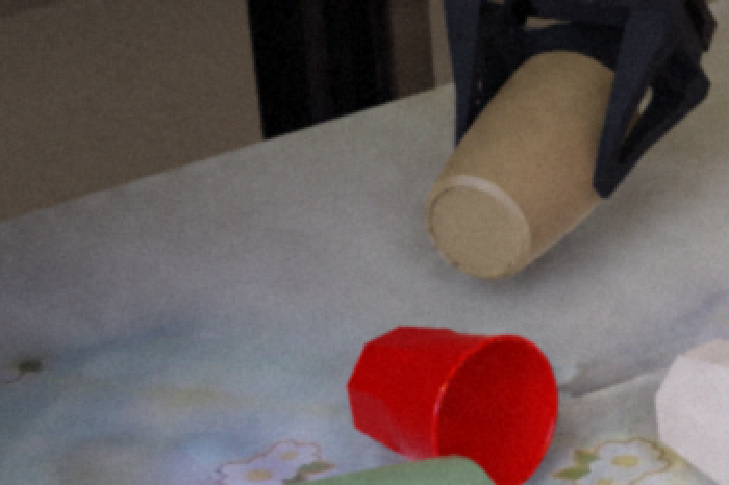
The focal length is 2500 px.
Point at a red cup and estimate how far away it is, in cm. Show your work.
Location: (394, 390)
Opposite edges: (358, 360), (553, 430)
Size in pixels = √((553 - 358)² + (430 - 360)²) = 207 px
True size ≈ 8.2 cm
Distance = focal length × true size / size in pixels = 2500 × 8.2 / 207 = 99.0 cm
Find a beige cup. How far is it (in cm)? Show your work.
Location: (488, 182)
Opposite edges: (475, 120), (587, 214)
Size in pixels = √((587 - 475)² + (214 - 120)²) = 146 px
True size ≈ 6.5 cm
Distance = focal length × true size / size in pixels = 2500 × 6.5 / 146 = 111.3 cm
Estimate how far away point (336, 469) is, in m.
1.004
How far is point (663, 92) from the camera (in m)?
1.134
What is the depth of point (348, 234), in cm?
118.3
